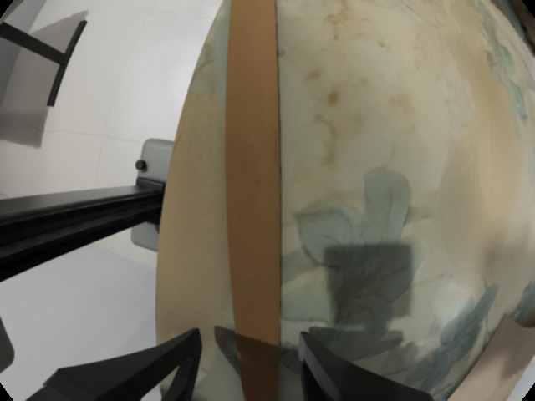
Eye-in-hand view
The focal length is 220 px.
- how much do we translate the arm in the plane perpendicular to the gripper's axis to target the brown wooden ruler at x=247, y=32
[inches]
- 0.0 inches left and 6.2 inches up
- For alignment with the surface at x=432, y=124, how should the TCP move sideways and vertically in the tool frame, in inches?
- 4.1 inches right and 4.5 inches up
- how much to move the arm left or right and up or down so it lines up with the surface at x=414, y=333
[inches]
- 4.3 inches right and 0.9 inches down
- Test item: indicate whether the surface at x=386, y=129 is located left or right of the gripper.
- Right
- Quick check: fingertips to the brown wooden ruler at x=247, y=32, along the approach axis, how far, in inches?
- 0.4 inches
- How far forward until the jaws are level with the surface at x=414, y=333, in inches?
- 0.5 inches
